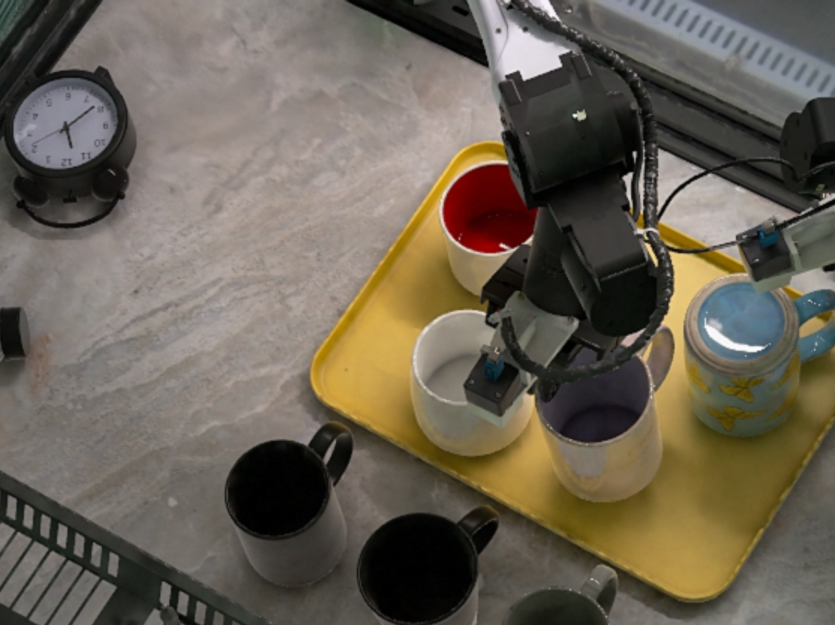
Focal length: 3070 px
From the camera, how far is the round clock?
2.5 m.
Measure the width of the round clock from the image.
0.1 m.
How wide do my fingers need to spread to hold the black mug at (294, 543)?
0.1 m.
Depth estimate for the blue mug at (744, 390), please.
2.3 m.
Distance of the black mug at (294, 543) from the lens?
2.3 m.
